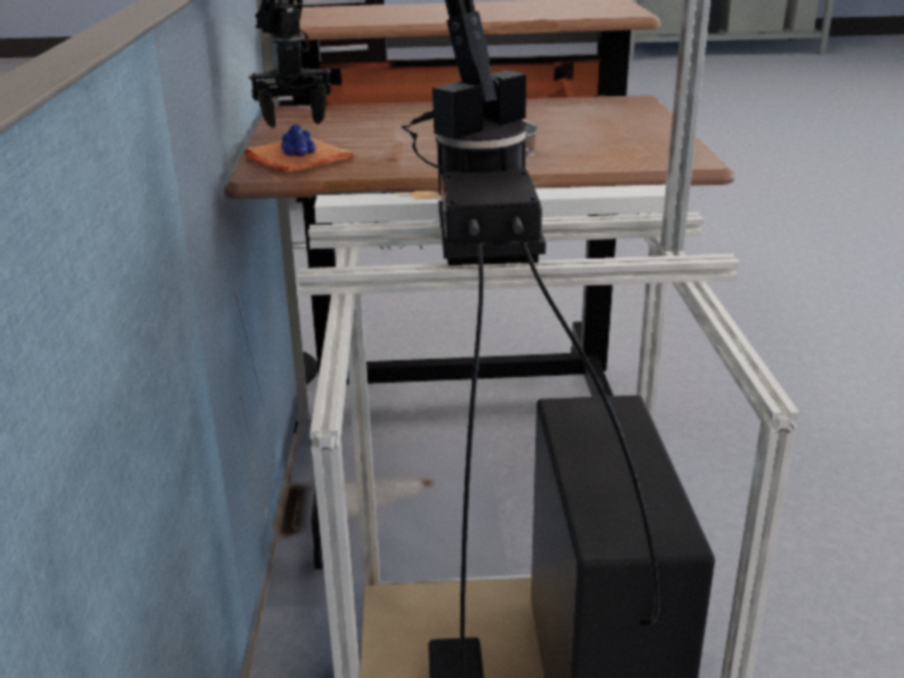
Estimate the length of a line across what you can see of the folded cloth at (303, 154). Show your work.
Real size ≈ 13.2 cm
Endpoints: (251, 159), (351, 151)
Size in pixels = √((351 - 251)² + (159 - 151)²) = 100 px
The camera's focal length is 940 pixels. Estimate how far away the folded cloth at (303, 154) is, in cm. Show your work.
Distance from the camera = focal length × real size / size in pixels = 940 × 13.2 / 100 = 124.1 cm
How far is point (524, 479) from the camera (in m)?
1.669
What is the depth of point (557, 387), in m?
1.947
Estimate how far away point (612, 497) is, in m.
0.885
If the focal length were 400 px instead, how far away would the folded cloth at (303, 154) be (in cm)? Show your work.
Distance from the camera = focal length × real size / size in pixels = 400 × 13.2 / 100 = 52.8 cm
